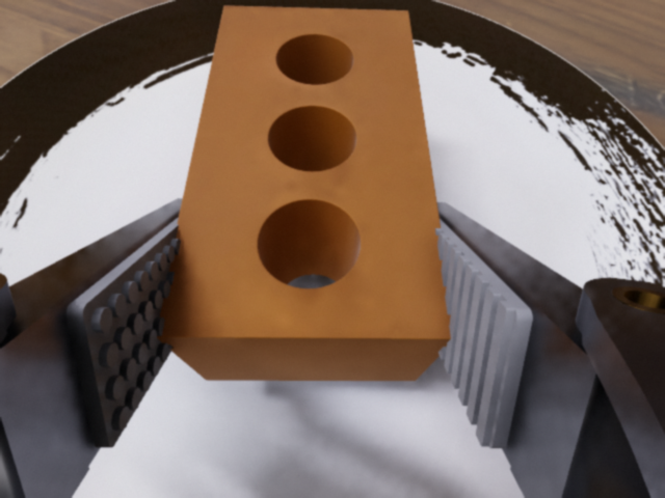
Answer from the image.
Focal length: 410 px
depth reading for the orange brick at x=297, y=191: 8.6cm
Euclidean the surface at x=255, y=407–the orange brick at x=297, y=191: 6.8cm
nearer item, the surface at x=471, y=414 vs the surface at x=298, y=193: The surface at x=471, y=414
proximity winner the surface at x=470, y=342 vs the surface at x=52, y=23: The surface at x=470, y=342
the surface at x=298, y=193 ↔ the surface at x=470, y=342 distance: 4.5cm
est. distance the surface at x=336, y=263 to the surface at x=471, y=414: 5.3cm
